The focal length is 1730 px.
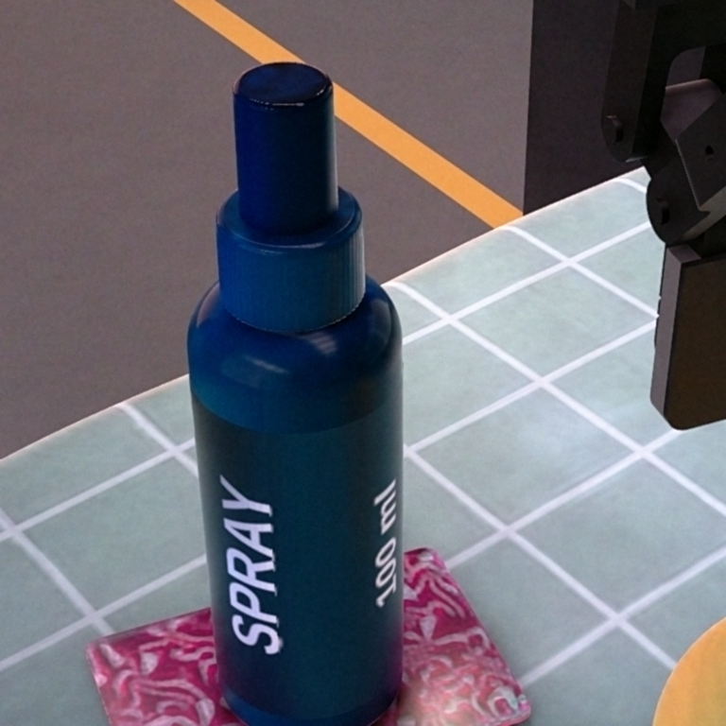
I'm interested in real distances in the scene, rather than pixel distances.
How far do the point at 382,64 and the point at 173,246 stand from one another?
0.454 meters

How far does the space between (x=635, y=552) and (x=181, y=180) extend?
1.534 meters

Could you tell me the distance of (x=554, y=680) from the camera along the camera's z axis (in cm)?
38.6

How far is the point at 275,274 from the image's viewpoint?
30.2cm

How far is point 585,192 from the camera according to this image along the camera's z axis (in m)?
0.554

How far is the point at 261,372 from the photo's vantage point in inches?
12.17

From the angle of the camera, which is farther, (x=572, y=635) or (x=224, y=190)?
(x=224, y=190)

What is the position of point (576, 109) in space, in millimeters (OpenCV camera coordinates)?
(107, -127, 868)

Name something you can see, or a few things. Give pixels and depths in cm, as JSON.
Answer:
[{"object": "blue spray bottle", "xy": [314, 524], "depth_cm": 32.8}]

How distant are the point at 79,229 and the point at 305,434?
1.551 meters

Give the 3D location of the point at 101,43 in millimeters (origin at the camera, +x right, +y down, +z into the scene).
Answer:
(-327, -400, 2172)

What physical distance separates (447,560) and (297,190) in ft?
0.473

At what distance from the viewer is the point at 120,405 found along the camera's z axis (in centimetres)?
46.8

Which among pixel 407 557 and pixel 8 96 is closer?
pixel 407 557

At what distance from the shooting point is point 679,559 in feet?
1.362

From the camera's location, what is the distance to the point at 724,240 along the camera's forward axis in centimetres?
30.0

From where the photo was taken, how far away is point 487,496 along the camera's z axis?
43.3 cm

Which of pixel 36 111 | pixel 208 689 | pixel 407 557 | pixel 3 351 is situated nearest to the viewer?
pixel 208 689
